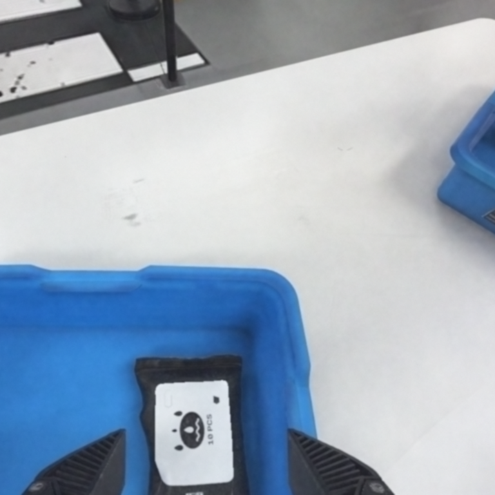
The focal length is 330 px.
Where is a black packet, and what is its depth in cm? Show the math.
Position in the image: (181, 449)
Endpoints: (142, 429), (242, 423)
Span in pixels = √((242 − 142)² + (429 − 423)²) = 100 px
True span ≈ 7.6 cm
Distance from the camera = focal length × true span / span in pixels = 330 × 7.6 / 100 = 25.1 cm
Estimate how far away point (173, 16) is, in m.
1.412
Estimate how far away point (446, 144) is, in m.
0.452
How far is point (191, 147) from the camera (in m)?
0.427
